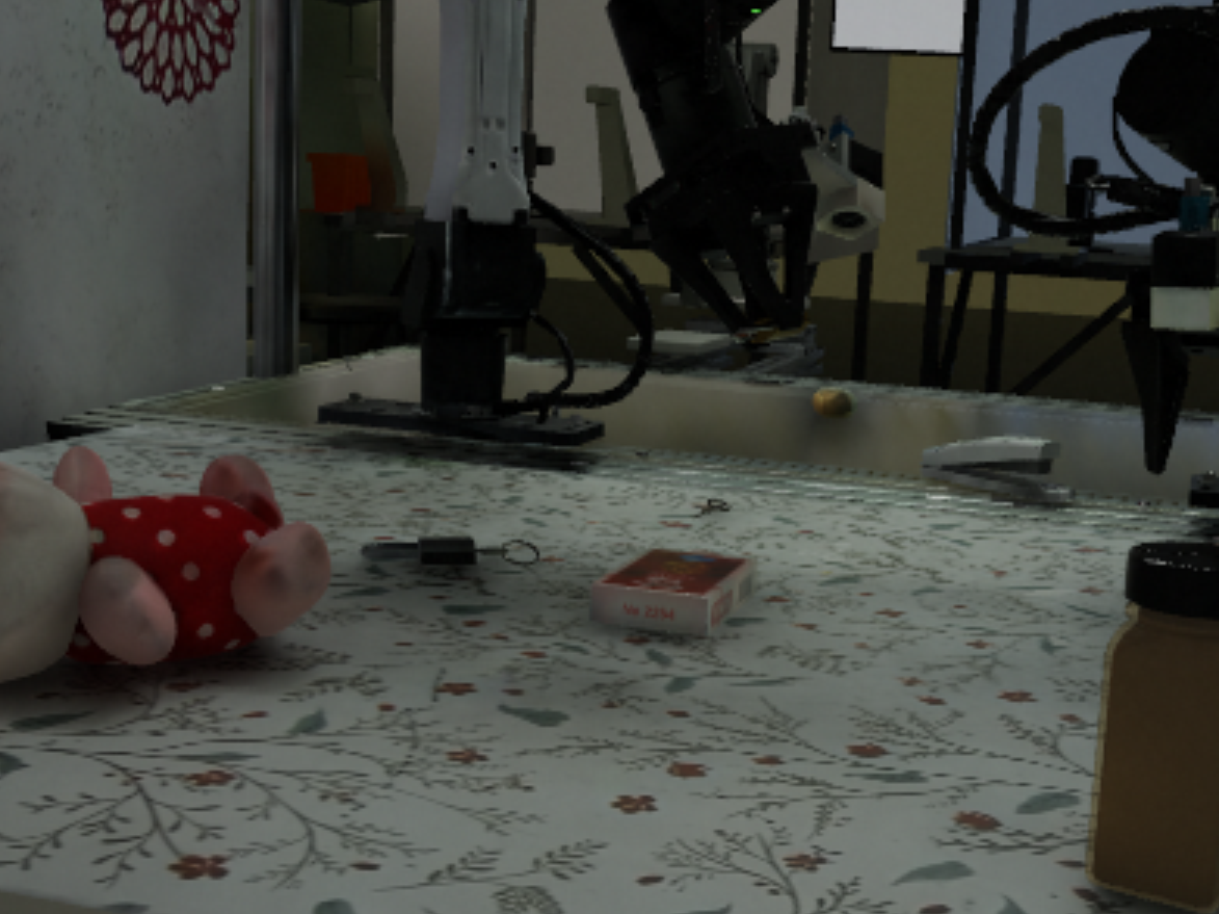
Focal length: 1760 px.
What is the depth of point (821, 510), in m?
1.123
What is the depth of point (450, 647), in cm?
77.8
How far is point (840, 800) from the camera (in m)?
0.617
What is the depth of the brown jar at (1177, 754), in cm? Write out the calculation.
True size ≈ 8.9 cm
Endpoints: (1161, 901), (1192, 618)
Size in the image = √((1192 − 1161)² + (901 − 618)²) = 285 px
Distance from the camera = focal length × true size / size in the image = 1760 × 8.9 / 285 = 55.0 cm
